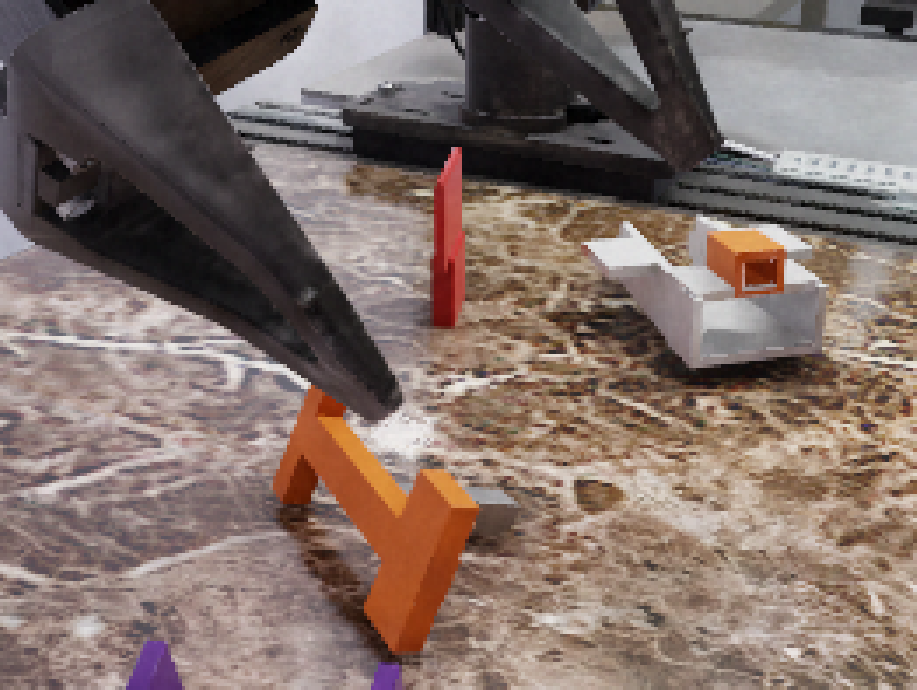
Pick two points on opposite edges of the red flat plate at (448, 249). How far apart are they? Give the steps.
Real size ≈ 6.7 cm
Endpoints: (448, 154), (448, 329)
Size in the image = 329 − 154 = 175 px
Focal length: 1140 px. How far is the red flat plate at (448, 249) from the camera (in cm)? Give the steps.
Distance from the camera = focal length × real size / size in the image = 1140 × 6.7 / 175 = 43.6 cm
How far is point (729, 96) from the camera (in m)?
0.79
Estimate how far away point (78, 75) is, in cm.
16.1
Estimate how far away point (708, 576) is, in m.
0.31
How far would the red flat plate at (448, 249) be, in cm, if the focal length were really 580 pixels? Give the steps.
Distance from the camera = focal length × real size / size in the image = 580 × 6.7 / 175 = 22.2 cm
